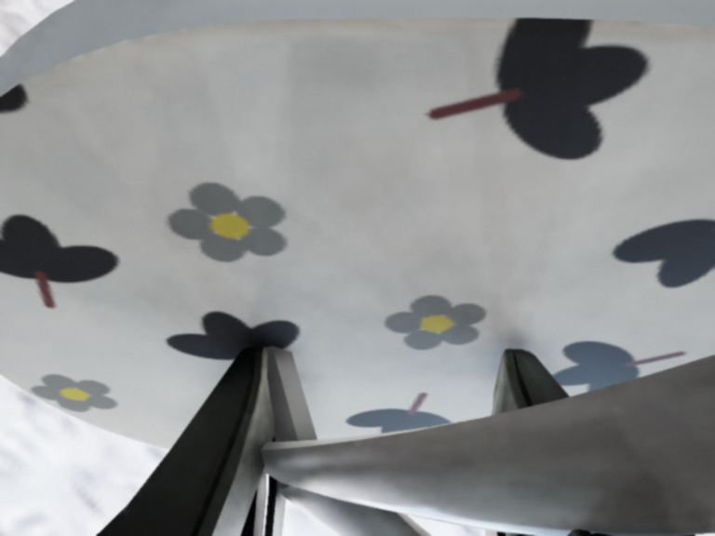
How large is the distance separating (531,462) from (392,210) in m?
0.030

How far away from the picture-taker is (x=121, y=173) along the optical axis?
0.071m

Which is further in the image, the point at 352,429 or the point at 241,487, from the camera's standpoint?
the point at 352,429

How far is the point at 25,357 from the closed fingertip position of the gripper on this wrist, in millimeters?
52

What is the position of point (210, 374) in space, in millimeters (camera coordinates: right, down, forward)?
(-22, 16, 105)

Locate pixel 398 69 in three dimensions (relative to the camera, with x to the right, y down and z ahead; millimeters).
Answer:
(4, -17, 60)

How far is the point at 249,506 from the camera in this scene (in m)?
0.077

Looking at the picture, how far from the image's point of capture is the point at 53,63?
0.061 metres

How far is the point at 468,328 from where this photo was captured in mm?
94

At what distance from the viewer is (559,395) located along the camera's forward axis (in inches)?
3.35

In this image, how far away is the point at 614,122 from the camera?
0.212 ft

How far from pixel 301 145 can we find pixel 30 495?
123mm

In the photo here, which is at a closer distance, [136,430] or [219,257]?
[219,257]

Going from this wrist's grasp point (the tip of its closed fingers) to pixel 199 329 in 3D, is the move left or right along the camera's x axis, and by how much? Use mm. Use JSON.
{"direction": "left", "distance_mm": 25}

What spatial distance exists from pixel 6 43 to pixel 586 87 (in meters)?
0.163

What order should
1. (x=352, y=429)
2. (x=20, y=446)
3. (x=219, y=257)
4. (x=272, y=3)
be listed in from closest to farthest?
1. (x=272, y=3)
2. (x=219, y=257)
3. (x=352, y=429)
4. (x=20, y=446)

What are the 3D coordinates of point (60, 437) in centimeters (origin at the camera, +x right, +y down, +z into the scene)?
(-6.9, 3.9, 16.1)

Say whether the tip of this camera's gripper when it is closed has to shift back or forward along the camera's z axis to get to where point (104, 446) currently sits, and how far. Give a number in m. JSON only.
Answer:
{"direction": "forward", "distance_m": 0.073}

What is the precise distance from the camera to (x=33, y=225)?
0.078 metres

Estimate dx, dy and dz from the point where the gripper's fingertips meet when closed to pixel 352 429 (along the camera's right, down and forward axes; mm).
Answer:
(-4, 11, 22)

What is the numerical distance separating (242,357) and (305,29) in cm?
5.0

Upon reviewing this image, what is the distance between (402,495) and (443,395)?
0.134 feet

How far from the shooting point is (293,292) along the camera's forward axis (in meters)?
0.088

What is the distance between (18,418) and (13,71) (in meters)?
0.110

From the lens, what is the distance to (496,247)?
8.0 cm

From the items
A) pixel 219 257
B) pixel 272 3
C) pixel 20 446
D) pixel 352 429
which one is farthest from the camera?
pixel 20 446

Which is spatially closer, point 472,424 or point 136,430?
point 472,424
